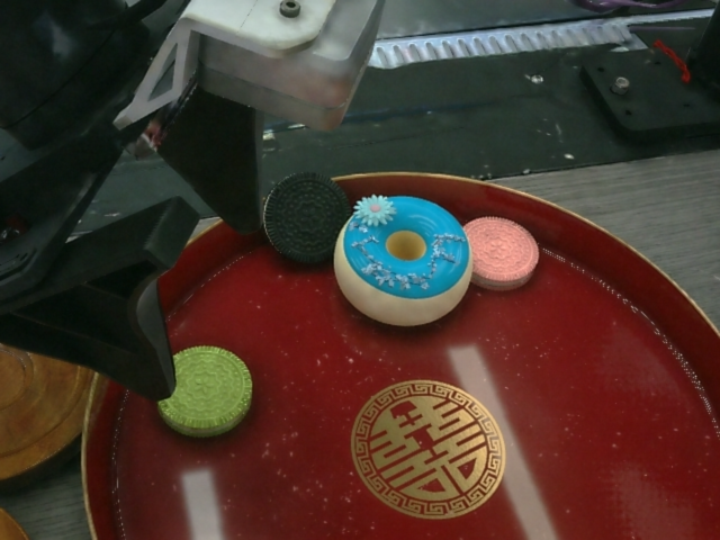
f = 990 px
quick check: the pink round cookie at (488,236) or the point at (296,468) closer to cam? The point at (296,468).
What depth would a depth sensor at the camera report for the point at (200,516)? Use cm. 42.1 cm.
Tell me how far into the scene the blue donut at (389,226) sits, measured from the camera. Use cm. 49.3 cm.
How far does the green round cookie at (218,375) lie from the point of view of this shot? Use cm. 45.5 cm.
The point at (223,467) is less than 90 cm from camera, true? Yes.
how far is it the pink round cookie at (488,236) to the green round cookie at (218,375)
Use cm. 16.3 cm.
